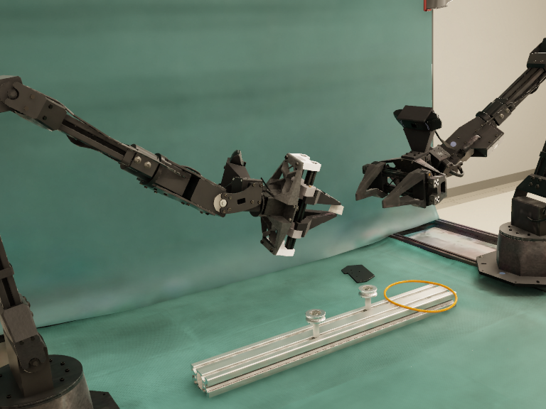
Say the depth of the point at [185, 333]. Roughly 112.4 cm.
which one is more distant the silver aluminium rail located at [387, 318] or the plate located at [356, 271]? The plate.
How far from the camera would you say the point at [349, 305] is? Roughly 119.2 cm.
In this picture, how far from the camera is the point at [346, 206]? Roughly 150.0 cm.
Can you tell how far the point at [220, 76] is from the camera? Roughly 127.8 cm.
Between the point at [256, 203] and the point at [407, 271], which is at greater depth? The point at [407, 271].
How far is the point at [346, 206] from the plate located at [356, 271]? Roughly 20.3 cm.
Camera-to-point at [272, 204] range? Roughly 91.9 cm.
